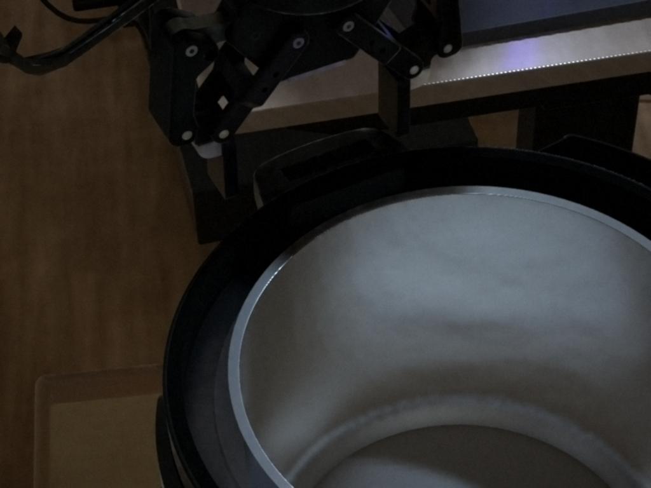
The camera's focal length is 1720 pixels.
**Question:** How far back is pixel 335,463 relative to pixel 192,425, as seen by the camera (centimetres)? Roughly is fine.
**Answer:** Around 16cm.

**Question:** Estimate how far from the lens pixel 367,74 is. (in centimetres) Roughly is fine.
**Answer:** Around 116cm.

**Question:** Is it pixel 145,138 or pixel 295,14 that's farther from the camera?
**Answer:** Pixel 145,138.

